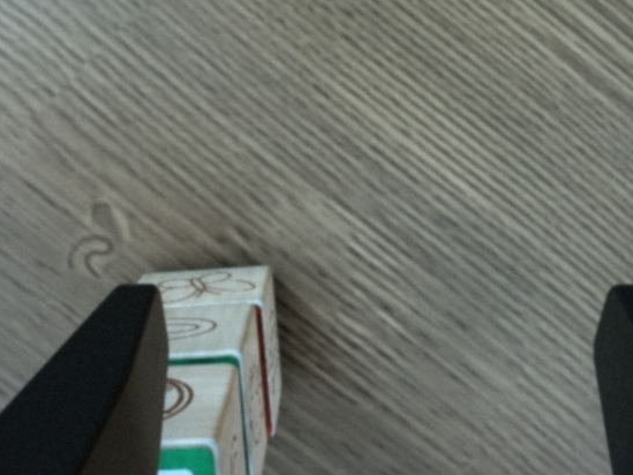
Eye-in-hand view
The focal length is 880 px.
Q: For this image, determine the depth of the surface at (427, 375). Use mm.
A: Maybe 211 mm.
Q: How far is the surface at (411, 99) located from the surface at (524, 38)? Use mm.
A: About 28 mm apart.
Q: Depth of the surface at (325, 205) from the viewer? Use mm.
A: Looks like 202 mm.
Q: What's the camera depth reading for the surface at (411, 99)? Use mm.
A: 196 mm, roughly.
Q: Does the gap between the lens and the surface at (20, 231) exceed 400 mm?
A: No.
